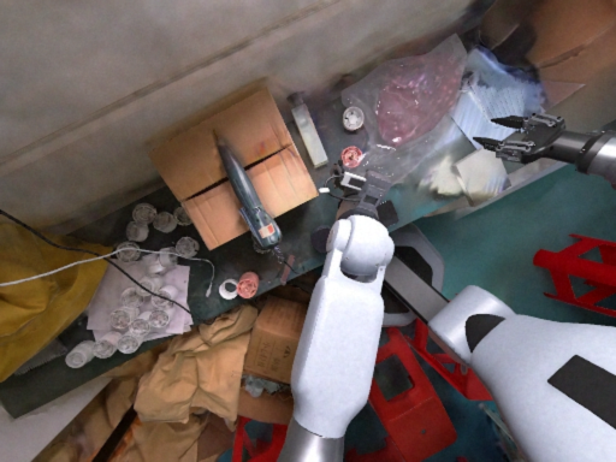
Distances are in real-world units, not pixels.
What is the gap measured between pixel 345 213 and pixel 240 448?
142.9cm

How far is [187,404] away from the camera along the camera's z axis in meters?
0.985

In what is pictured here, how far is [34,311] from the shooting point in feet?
1.441

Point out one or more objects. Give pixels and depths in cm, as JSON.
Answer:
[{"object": "clear plastic bag", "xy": [418, 102], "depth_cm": 59.5}, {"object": "electric screwdriver", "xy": [256, 218], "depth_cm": 47.9}, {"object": "brown cardboard box", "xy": [217, 201], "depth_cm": 50.7}, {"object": "red stool", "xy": [419, 406], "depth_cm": 107.1}]

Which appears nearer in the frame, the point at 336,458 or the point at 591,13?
the point at 336,458

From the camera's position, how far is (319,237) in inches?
26.14

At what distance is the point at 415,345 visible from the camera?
1415mm

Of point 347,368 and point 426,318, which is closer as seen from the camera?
point 347,368

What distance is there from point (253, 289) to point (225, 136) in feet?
1.311

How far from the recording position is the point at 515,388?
1.292 feet

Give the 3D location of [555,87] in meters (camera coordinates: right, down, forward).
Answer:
(0.677, -0.394, 0.660)

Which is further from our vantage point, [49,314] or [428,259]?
[428,259]

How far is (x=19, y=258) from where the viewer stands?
444mm

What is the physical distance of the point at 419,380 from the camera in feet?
3.791

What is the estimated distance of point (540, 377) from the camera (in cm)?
37.2

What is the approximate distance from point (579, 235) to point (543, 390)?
5.774ft

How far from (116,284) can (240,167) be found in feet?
1.780

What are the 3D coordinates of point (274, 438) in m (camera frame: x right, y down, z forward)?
(-0.158, 0.992, 1.151)
